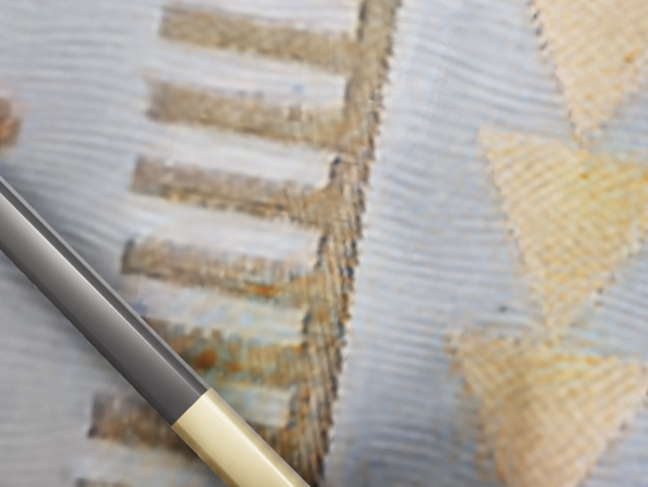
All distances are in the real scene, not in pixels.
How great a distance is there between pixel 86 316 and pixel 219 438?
2.2 centimetres

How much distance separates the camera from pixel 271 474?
0.439 ft

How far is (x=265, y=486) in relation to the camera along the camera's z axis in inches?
5.26

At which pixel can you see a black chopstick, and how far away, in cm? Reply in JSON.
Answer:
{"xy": [226, 447], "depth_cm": 13.4}

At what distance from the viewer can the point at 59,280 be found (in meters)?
0.134

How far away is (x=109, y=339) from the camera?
0.440ft

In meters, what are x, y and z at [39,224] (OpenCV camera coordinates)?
(-0.035, -0.002, 0.135)

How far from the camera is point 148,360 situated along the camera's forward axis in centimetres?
13.4

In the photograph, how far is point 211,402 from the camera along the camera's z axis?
0.440ft

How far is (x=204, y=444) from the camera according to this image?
0.439ft

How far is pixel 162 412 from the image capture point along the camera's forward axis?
0.134 m

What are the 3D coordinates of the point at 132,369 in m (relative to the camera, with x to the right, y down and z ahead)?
(-0.024, 0.016, 0.134)
